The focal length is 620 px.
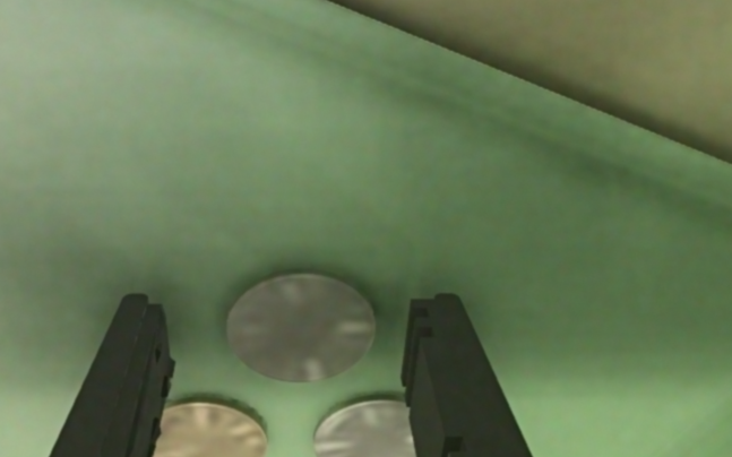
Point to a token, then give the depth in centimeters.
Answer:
[205,425], 11.1 centimeters

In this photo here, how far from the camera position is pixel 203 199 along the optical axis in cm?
8.6

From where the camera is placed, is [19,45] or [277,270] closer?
[19,45]

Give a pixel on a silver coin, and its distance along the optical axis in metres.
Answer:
[284, 321], 0.098 metres

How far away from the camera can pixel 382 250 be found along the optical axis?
95 mm

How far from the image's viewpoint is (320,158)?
85mm

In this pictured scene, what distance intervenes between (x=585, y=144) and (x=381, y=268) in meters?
0.034

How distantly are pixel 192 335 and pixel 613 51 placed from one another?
0.075 m

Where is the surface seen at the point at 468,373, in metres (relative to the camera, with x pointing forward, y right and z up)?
(0.081, 0.013, -0.018)

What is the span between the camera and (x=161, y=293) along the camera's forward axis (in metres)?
0.095

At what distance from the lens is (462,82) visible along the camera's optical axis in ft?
0.239

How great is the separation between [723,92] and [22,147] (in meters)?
0.095

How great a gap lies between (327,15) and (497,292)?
2.16 inches

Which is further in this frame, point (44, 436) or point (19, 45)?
point (44, 436)

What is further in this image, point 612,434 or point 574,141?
point 612,434

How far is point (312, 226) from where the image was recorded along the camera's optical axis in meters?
0.091

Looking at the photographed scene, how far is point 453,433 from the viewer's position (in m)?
0.072

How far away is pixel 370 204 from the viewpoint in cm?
9.0

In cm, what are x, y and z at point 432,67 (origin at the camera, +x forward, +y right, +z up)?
(7.1, 0.7, 1.8)
